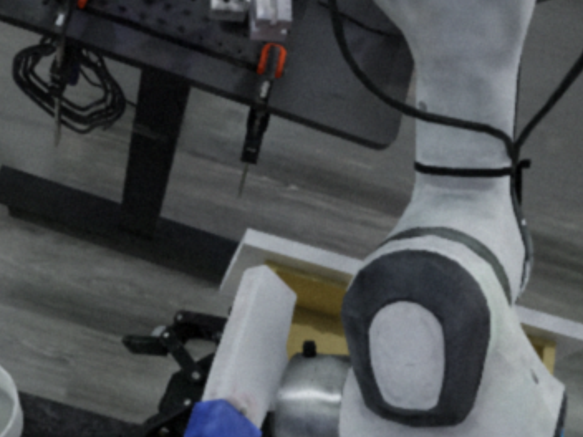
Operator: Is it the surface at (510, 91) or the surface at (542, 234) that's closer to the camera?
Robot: The surface at (510, 91)
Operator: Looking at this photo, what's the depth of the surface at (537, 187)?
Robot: 80.3 inches
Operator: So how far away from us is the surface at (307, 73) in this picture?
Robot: 42.1 inches
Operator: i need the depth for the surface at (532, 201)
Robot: 79.5 inches
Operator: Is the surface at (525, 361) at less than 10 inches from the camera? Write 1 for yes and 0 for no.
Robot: 0
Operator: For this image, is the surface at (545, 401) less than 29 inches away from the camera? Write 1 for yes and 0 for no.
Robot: 1
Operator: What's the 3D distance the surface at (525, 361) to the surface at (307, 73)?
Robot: 25.3 inches
